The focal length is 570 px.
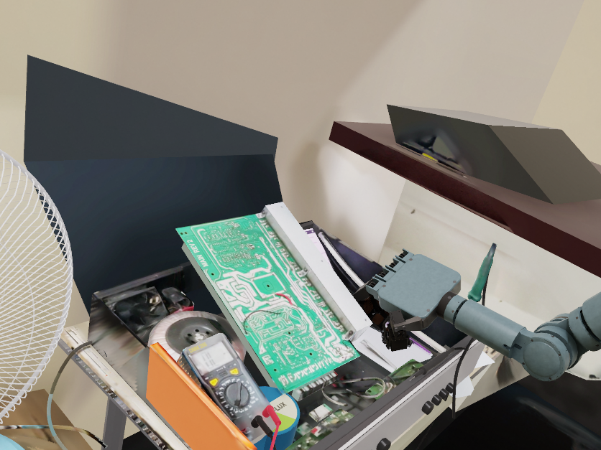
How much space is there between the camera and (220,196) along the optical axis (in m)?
1.100

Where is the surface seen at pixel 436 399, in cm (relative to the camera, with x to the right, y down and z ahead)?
(19.7, 25.4, 81.4)

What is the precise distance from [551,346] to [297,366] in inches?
13.22

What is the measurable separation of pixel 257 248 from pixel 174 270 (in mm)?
129

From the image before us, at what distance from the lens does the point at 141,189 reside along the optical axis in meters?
0.997

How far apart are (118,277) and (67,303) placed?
0.496 ft

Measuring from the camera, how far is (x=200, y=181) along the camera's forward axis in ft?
3.607

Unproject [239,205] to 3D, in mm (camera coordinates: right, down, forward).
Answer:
(-115, -36, 1113)

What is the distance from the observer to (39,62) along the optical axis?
33.36 inches

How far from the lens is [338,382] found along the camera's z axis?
81.0cm

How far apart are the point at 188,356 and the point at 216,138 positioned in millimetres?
577

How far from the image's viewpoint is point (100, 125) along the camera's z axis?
3.158 feet

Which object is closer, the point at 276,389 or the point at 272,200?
the point at 276,389

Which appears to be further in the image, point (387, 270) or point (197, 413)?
point (387, 270)

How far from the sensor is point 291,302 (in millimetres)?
854

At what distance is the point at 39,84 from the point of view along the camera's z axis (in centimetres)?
86.2

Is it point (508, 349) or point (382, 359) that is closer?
point (508, 349)
